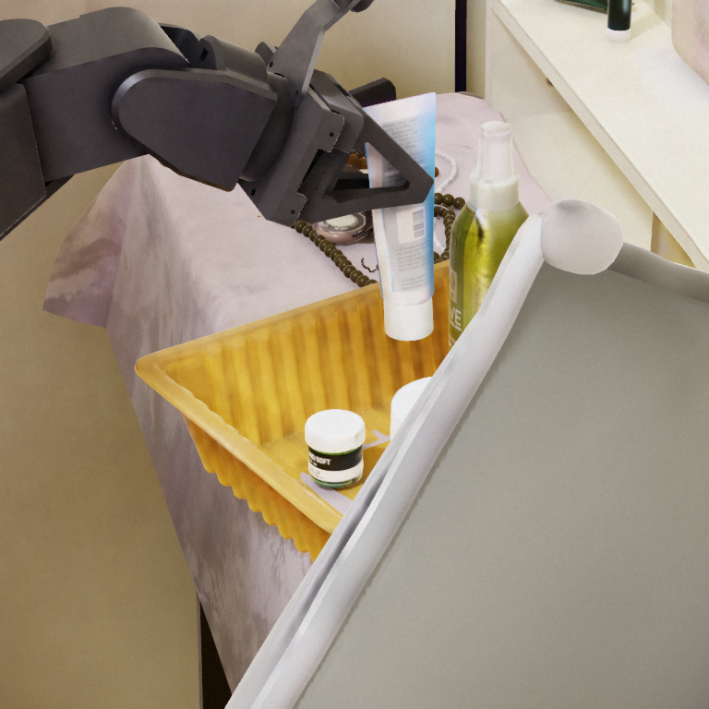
A string stretched from the dark bead necklace at column 348, row 269 to the small jar at column 350, row 474 would measure 25 centimetres.
The small jar at column 350, row 474 is at a depth of 142 centimetres.
Subtracting the depth of the spot at column 372, row 136 from that of the dark bead necklace at column 348, row 269 gives 28 centimetres.
